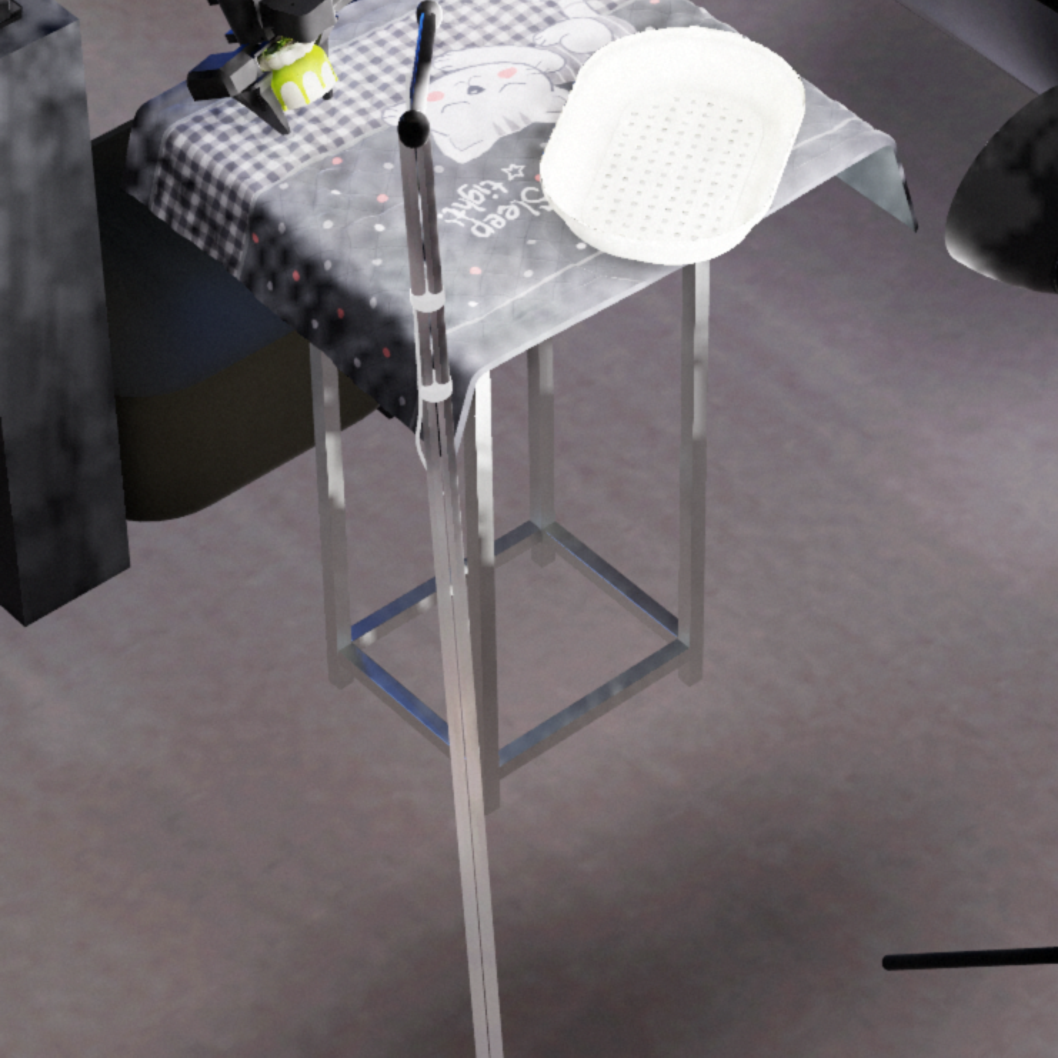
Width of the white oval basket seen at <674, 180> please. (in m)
0.22
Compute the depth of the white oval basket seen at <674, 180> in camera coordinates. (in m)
4.48
